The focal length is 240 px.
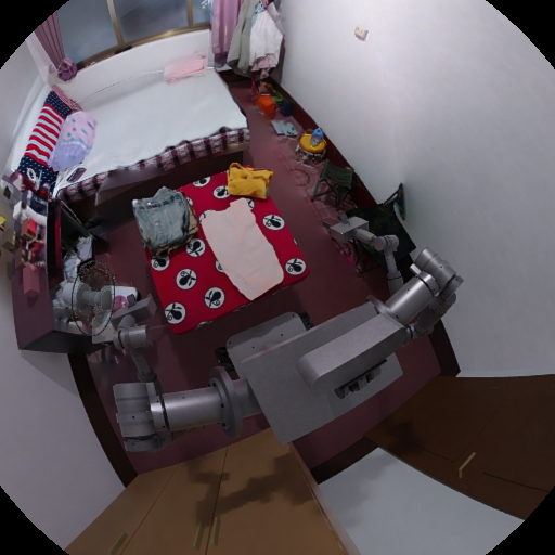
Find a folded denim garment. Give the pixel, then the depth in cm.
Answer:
(164, 218), 118.8 cm

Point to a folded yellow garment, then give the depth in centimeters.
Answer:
[252, 183], 136.5 centimeters

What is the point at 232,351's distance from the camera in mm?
1350

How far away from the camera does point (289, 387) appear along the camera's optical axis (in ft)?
1.336

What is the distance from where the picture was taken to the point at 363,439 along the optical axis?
1.479 meters

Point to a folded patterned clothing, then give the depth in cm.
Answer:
[164,250], 118.6 cm

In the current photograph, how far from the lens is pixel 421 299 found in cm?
51.6

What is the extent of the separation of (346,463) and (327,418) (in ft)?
4.650

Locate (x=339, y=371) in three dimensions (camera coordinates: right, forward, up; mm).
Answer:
(73, 260, -110)

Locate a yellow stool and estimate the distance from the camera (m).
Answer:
[306, 141], 2.064 m

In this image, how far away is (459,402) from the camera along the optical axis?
112.1 cm

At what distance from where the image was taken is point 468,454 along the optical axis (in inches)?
26.58

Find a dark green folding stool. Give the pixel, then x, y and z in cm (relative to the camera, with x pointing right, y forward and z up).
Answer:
(338,171), at (52.9, 188.1, 91.3)

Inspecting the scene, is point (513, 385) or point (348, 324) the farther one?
point (513, 385)

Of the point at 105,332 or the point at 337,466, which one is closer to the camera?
the point at 105,332

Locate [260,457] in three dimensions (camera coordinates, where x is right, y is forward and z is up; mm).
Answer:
(-89, 1010, -953)

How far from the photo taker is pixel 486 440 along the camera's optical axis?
66.8 cm

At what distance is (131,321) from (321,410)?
1.832ft

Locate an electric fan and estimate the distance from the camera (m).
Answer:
[92,308], 0.824 m

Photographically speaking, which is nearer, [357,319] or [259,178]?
[357,319]

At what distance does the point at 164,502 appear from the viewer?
724mm

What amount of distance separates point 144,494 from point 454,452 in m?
1.732

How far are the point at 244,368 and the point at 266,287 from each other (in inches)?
32.17
